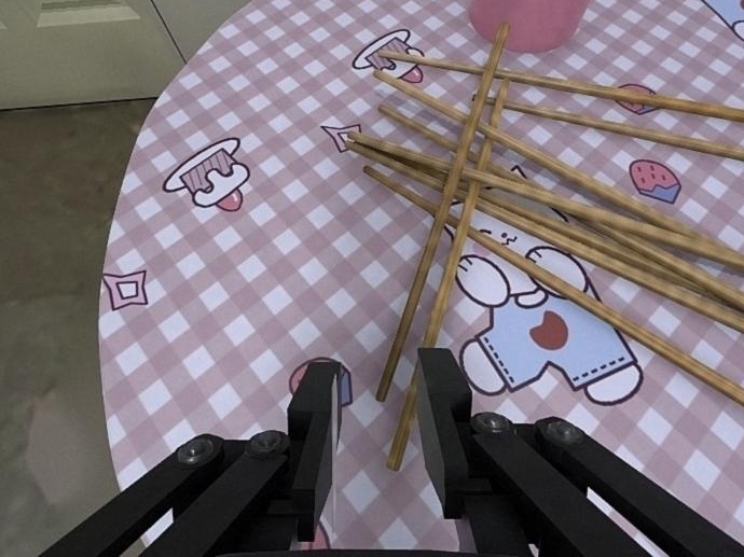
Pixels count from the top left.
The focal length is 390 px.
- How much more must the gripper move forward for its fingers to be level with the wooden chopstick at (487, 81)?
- 0.16 meters
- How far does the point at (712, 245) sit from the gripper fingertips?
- 0.23 meters
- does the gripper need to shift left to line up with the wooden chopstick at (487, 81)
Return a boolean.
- False
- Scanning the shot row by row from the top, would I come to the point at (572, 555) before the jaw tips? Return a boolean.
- False
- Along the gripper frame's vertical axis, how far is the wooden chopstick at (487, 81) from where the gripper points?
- Up: 0.11 meters
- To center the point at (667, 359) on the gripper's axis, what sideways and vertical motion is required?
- Right: 0.15 meters and down: 0.04 meters
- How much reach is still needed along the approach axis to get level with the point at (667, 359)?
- 0.10 meters
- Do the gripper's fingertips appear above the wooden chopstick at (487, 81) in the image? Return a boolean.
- False
